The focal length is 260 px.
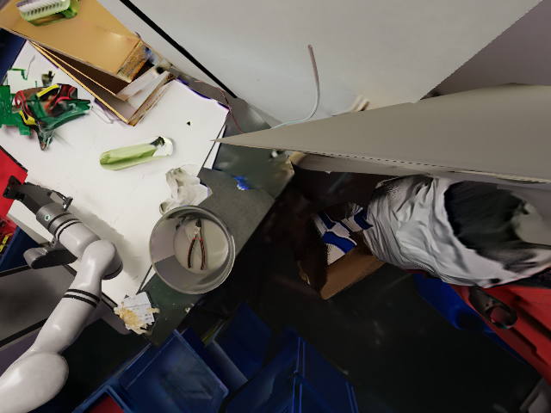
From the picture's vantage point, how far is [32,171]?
680 mm

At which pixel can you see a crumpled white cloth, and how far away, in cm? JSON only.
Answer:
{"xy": [188, 189], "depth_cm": 61.2}

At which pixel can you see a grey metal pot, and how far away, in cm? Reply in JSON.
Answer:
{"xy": [193, 279], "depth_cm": 61.6}

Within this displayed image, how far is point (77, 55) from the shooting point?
0.576 metres

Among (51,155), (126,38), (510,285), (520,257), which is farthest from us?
(510,285)

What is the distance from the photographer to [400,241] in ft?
2.325

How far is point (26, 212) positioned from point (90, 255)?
0.363m

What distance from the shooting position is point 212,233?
632mm

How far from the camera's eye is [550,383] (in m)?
0.857

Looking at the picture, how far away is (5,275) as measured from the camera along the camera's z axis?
0.747 m

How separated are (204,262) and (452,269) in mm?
600

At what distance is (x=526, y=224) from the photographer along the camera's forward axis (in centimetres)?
59.2

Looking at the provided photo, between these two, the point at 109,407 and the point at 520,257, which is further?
the point at 109,407

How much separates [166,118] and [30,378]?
529 mm

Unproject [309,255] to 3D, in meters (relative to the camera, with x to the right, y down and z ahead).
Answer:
(0.158, 0.230, 1.224)

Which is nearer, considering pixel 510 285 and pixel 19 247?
pixel 510 285

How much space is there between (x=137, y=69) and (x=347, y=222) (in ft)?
2.887

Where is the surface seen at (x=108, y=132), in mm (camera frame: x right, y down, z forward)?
(-414, -184, 649)

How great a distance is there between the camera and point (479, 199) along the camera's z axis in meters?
0.596
